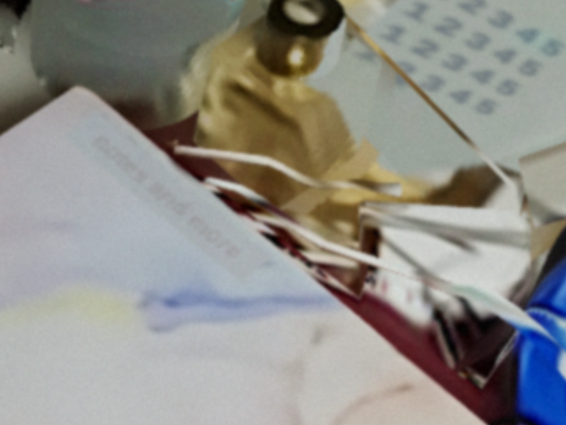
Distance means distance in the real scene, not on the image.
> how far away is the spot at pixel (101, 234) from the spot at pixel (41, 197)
Around 0.02 meters
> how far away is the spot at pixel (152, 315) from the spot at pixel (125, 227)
Around 0.03 meters
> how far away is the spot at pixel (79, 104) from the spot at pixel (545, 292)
Around 0.15 meters
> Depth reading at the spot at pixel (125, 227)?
Around 1.20 meters
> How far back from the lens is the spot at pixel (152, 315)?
Around 1.19 meters
